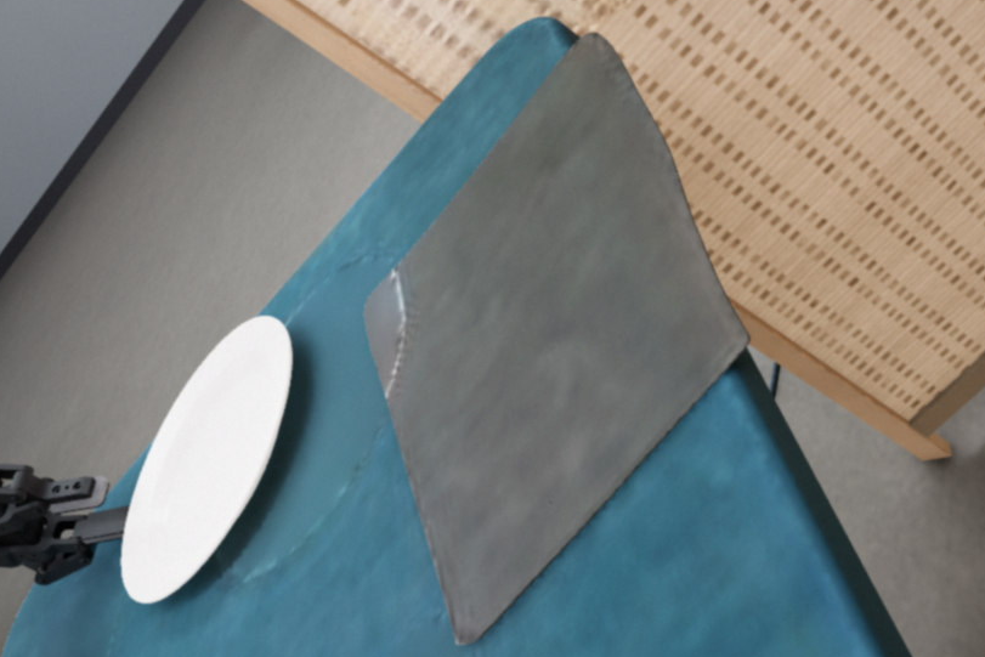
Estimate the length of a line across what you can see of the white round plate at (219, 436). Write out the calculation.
True size ~ 20.2 cm
Opposite edges: (136, 600), (277, 319)
Size in pixels = sqrt((277 - 136)**2 + (600 - 319)**2) = 314 px
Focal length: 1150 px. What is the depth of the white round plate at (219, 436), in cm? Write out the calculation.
Depth = focal length * true size / size in pixels = 1150 * 20.2 / 314 = 74.0 cm
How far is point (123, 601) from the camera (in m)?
0.81
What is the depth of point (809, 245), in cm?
103.9
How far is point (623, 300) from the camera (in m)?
0.53
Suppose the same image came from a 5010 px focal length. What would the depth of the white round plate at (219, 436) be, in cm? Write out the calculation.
Depth = focal length * true size / size in pixels = 5010 * 20.2 / 314 = 322.3 cm
